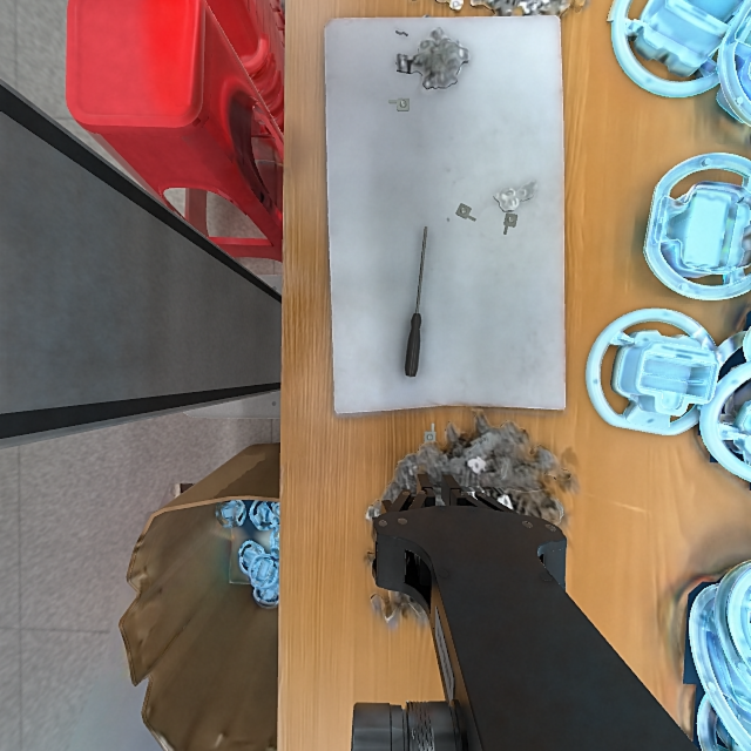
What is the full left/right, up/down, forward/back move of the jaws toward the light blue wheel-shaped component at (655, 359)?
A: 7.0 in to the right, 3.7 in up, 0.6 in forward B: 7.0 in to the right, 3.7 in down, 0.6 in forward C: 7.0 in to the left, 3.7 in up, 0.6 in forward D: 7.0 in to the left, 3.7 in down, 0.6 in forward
A
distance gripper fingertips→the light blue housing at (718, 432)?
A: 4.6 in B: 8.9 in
B
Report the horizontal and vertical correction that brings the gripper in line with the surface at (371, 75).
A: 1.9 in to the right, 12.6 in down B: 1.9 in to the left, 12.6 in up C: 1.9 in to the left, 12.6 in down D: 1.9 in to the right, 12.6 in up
B
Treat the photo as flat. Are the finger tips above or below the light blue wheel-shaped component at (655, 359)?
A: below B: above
A
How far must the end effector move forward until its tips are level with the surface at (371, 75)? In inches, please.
0.6 in
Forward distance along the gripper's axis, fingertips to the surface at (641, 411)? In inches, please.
0.7 in
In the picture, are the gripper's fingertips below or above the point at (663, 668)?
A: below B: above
B
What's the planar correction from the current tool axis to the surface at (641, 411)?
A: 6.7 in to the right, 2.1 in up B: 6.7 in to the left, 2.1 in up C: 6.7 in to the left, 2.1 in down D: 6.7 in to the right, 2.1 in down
A
